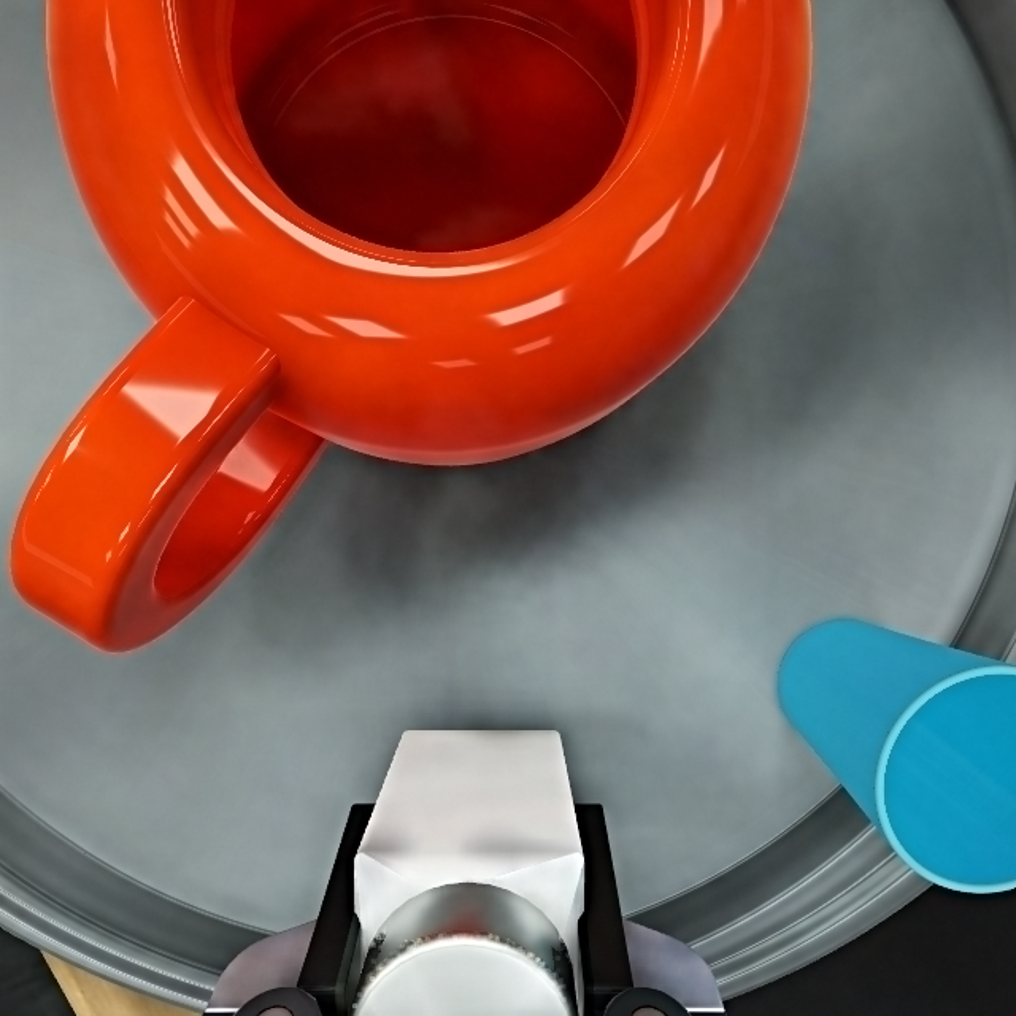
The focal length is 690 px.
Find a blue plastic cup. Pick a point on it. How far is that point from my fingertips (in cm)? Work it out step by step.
Where the fingertips would meet: at (477, 845), depth ≈ 13.2 cm
Blue plastic cup: at (908, 702), depth ≈ 12.0 cm
Forward = object depth - fingertip depth = 12.0 - 13.2 = -1.2 cm
Right of the fingertips ≈ 7.6 cm
Down from the fingertips ≈ -3.1 cm
Distance = √(forward² + right² + down²) = √((-1.2)² + 7.6² + (-3.1)²) = 8.3 cm
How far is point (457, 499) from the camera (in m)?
0.17
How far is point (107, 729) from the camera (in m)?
0.17
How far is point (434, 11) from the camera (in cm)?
15.0
